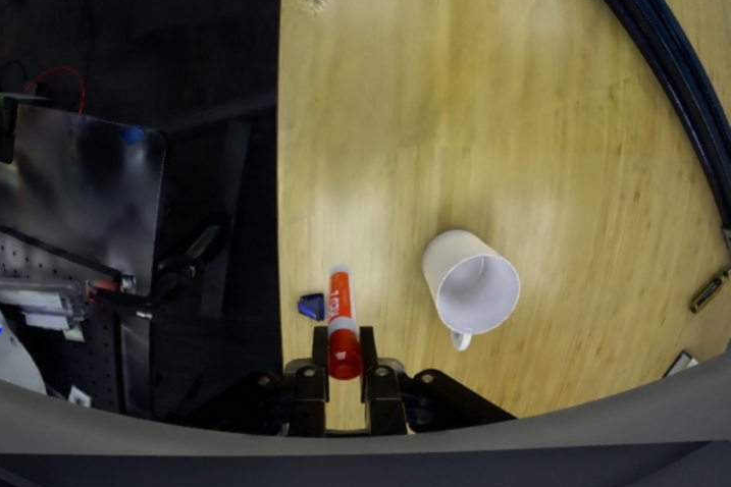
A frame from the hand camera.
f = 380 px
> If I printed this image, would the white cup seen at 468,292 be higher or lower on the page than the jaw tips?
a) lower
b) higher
b
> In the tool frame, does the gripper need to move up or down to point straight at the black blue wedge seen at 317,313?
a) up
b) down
b
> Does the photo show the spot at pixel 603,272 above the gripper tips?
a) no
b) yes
b
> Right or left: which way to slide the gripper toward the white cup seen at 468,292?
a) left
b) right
b
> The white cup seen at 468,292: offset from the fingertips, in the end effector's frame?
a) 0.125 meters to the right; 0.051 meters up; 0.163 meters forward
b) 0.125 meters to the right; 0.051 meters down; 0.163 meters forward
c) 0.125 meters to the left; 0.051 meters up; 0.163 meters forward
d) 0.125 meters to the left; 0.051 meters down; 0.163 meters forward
b
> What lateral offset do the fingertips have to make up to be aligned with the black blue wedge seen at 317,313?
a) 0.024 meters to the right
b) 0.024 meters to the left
b
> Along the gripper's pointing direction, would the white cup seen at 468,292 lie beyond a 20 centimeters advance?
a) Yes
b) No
b
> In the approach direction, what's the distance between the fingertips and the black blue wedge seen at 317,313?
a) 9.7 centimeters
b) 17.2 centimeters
b
